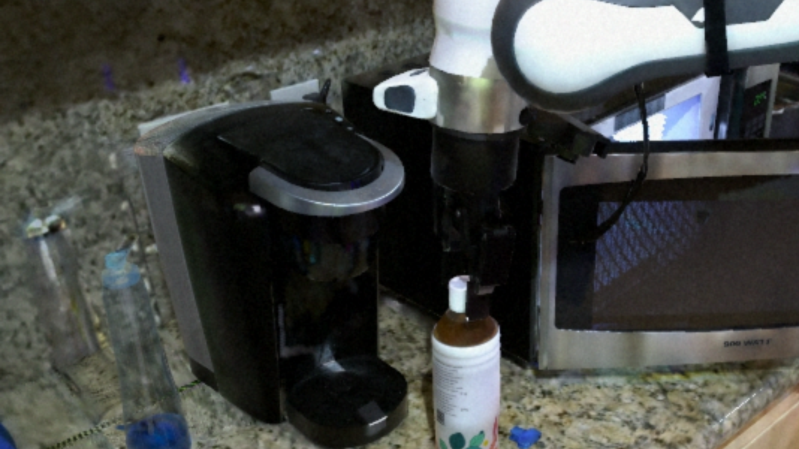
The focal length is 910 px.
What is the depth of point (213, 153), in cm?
88.0
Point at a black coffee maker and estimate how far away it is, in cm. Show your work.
Location: (276, 340)
Edges: (275, 104), (319, 444)
Apparent size = sqrt((319 - 275)^2 + (444 - 104)^2) = 343 px
True size: about 35.3 cm
Depth = focal length * true size / apparent size = 910 * 35.3 / 343 = 93.7 cm
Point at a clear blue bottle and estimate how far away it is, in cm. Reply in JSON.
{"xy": [156, 433], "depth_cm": 89.3}
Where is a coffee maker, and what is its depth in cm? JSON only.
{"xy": [154, 139], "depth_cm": 91.4}
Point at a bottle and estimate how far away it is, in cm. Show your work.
Location: (467, 359)
Edges: (432, 390), (499, 390)
Apparent size = 499 - 432 = 67 px
True size: about 6.5 cm
Depth = focal length * true size / apparent size = 910 * 6.5 / 67 = 88.3 cm
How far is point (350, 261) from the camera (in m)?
0.87
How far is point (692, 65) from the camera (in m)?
0.60
